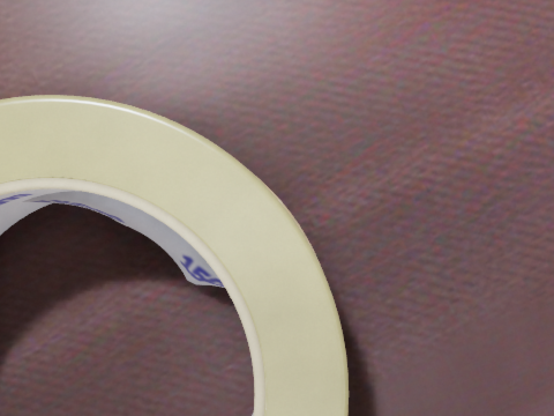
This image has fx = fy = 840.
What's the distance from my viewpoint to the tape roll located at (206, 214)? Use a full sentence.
Along the camera's viewing axis, the tape roll located at (206, 214) is 15.6 cm out.
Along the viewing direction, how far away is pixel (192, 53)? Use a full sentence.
The image puts pixel (192, 53) at a depth of 20.4 cm.
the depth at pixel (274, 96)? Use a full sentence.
In this image, the depth of pixel (274, 96) is roughly 20.4 cm.
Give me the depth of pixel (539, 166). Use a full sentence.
Looking through the camera, pixel (539, 166) is about 20.2 cm away.
